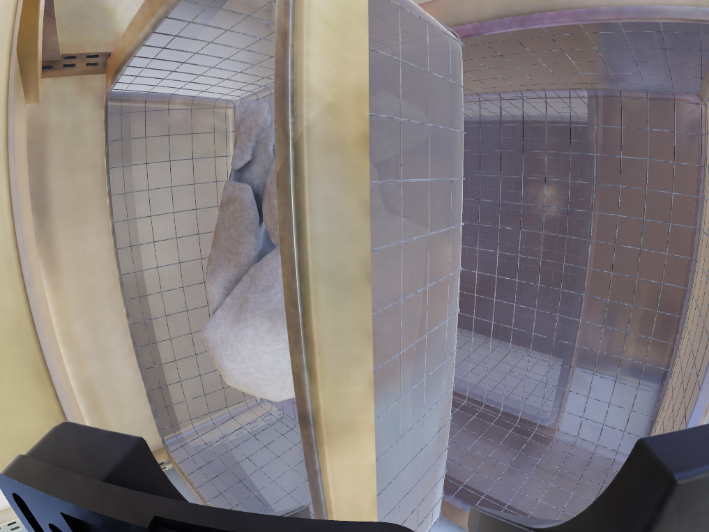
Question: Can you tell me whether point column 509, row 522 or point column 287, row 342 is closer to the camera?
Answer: point column 509, row 522

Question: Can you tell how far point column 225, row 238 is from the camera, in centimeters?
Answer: 32.6

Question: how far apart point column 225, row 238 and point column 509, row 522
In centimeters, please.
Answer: 29.8

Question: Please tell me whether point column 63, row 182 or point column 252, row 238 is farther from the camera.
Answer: point column 63, row 182

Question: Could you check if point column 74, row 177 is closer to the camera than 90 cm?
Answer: Yes.

